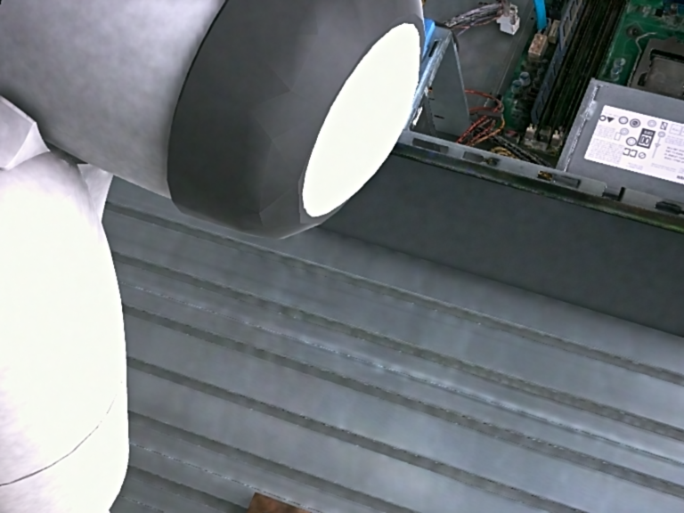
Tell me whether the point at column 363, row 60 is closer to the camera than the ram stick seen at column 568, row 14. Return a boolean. True
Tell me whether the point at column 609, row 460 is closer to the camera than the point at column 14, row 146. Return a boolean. False
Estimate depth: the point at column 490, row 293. 108.5 cm
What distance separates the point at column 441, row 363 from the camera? 108.1 cm
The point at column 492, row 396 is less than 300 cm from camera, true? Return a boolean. True
